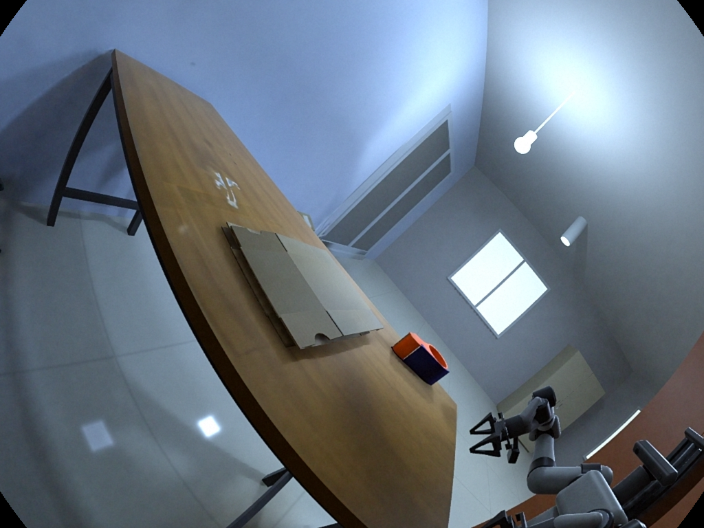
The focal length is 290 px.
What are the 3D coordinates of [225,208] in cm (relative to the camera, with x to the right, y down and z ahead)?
(-23.7, -10.4, 50.1)

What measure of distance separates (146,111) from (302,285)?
0.564 m

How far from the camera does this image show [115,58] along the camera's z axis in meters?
0.533

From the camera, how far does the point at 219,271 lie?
35.6cm

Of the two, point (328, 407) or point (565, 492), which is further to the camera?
point (565, 492)

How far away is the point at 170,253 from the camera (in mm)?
306

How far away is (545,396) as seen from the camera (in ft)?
1.944

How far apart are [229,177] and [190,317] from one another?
1.485 ft

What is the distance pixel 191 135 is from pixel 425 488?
89.2cm

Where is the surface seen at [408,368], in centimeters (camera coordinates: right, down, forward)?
(12.9, 23.9, 62.6)

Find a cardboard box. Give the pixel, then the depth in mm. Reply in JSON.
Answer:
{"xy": [296, 265], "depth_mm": 485}

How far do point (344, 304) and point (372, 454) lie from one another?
10.85 inches

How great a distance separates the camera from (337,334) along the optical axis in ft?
1.383

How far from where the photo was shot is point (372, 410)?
0.390m

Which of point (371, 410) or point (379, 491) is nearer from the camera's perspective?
point (379, 491)

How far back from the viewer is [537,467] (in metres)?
0.535

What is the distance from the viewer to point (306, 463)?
231 mm

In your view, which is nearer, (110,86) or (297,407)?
(297,407)
